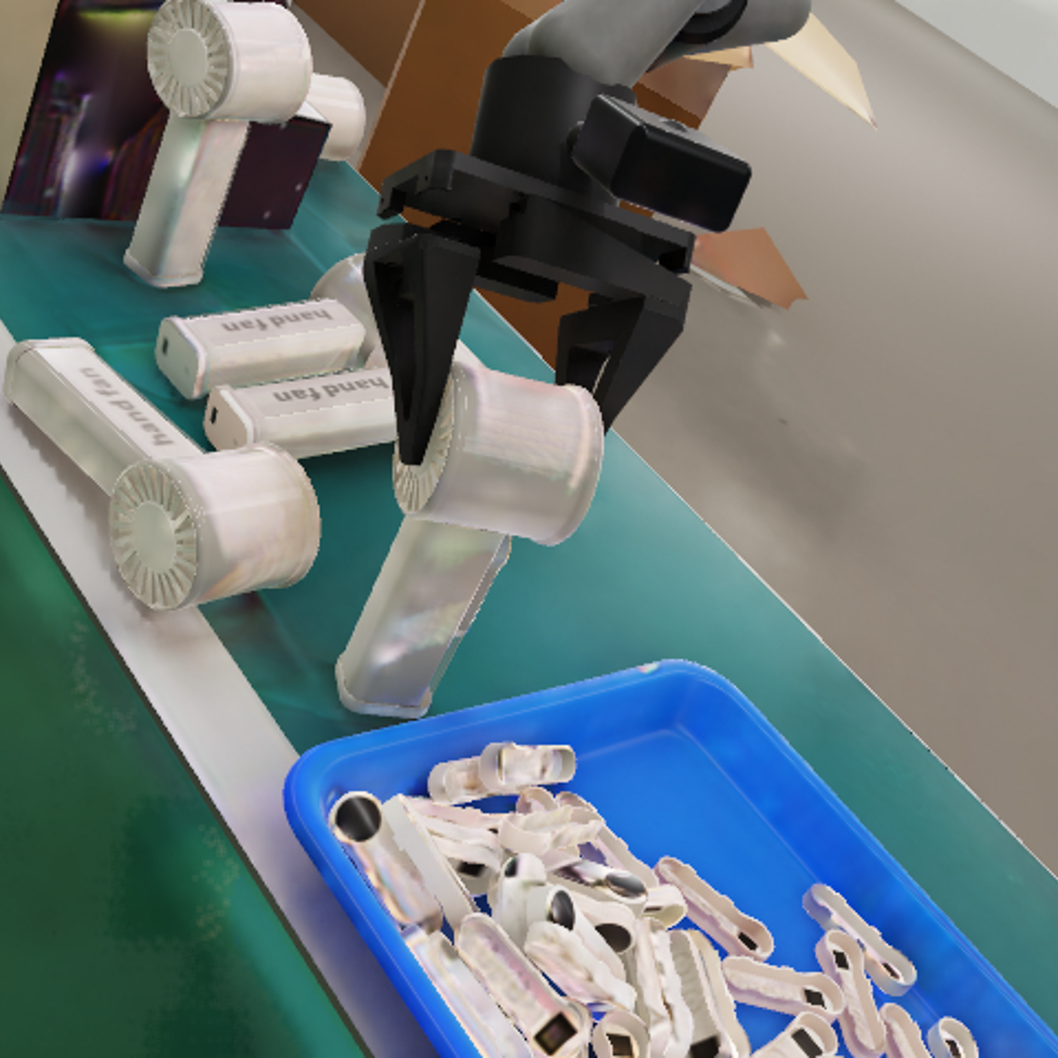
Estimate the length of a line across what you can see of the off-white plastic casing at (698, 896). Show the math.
Real size ≈ 5.5 cm
Edges: (659, 861), (766, 958)
Size in the image = √((766 - 659)² + (958 - 861)²) = 144 px
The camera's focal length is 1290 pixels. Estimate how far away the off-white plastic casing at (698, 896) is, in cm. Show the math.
Depth = focal length · real size / size in the image = 1290 · 5.5 / 144 = 49.3 cm
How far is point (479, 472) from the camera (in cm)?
43.4
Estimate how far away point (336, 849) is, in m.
0.412
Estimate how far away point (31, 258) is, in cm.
66.3
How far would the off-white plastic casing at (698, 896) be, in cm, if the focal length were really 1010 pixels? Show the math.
Depth = focal length · real size / size in the image = 1010 · 5.5 / 144 = 38.6 cm
